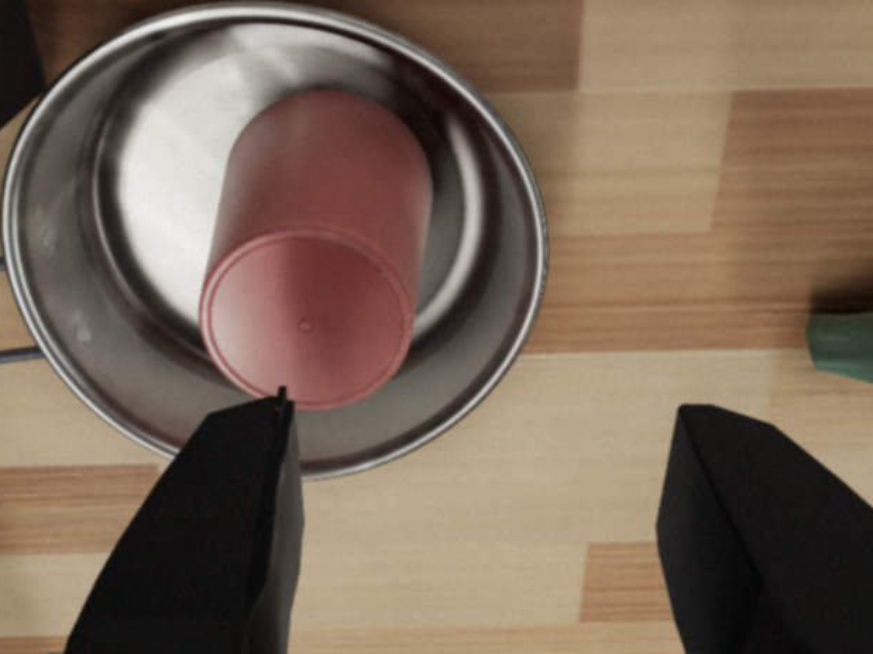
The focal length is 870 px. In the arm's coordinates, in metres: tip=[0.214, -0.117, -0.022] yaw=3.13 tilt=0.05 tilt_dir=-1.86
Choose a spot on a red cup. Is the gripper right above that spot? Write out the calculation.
Red cup: pixel (303, 202)
Going straight down, the gripper lands at: (452, 239)
Offset right in the image ≈ -0.025 m
Offset up in the image ≈ 0.028 m
Image right, in the arm's axes = (cos(yaw), sin(yaw)) = (cos(3.13), sin(3.13)) = (-1.000, 0.012)
Image up, in the arm's axes = (-sin(yaw), cos(yaw)) = (-0.012, -1.000)
Move = offset right × image right + offset up × image up = -0.025 × (-1.000, 0.012) + 0.028 × (-0.012, -1.000) = (0.025, -0.028) m
Target = tip + move = (0.214, -0.117) + (0.025, -0.028) = (0.239, -0.145) m
Length of the move = √(0.025² + (-0.028)²) = 0.038 m
Lined up (within 0.02 m)? 0.038 ≥ 0.02, so no
